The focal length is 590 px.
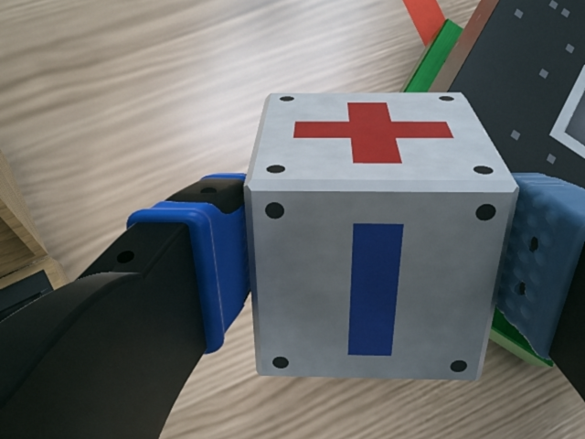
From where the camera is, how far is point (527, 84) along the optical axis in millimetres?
193

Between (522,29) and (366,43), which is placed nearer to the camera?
(522,29)

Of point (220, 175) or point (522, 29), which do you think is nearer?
point (220, 175)

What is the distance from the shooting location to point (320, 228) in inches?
4.20

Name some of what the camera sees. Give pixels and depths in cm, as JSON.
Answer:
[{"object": "white cube", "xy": [394, 198], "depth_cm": 10.3}]

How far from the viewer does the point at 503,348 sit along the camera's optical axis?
303 millimetres

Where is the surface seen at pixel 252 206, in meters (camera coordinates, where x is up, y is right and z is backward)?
(0.002, -0.007, -0.105)

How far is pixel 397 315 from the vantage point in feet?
0.381

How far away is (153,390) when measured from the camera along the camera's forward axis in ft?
0.300

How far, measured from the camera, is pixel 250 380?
27.6 centimetres

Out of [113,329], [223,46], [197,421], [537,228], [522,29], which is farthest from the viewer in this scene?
[223,46]

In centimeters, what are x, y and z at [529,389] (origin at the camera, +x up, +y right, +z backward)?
(-8.6, 12.1, -30.1)

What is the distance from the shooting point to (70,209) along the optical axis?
275mm

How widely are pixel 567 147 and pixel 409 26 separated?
16.2 cm

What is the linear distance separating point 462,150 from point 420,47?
0.762 ft

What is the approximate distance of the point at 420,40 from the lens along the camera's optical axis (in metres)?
0.327
